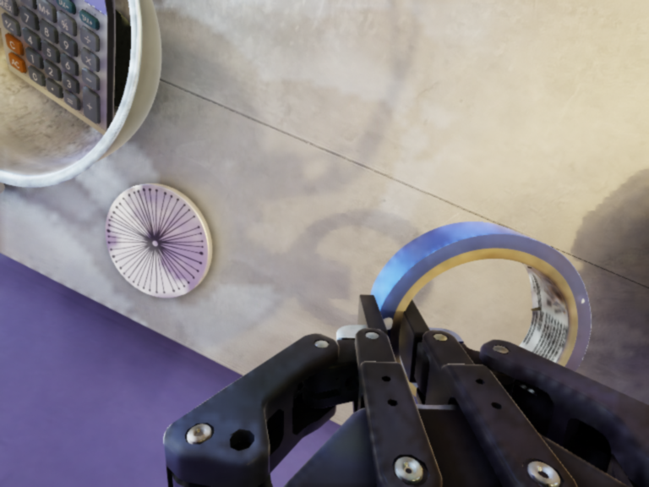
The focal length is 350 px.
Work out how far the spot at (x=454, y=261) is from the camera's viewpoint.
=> ~14.1 cm
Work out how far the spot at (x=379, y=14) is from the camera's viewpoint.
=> ~23.4 cm
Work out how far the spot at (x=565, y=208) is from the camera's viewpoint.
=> ~23.9 cm
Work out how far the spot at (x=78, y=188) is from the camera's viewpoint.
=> ~31.8 cm
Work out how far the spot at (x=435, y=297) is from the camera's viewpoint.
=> ~27.2 cm
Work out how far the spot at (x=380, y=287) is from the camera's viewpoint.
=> ~15.7 cm
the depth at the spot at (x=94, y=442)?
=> ~25.4 cm
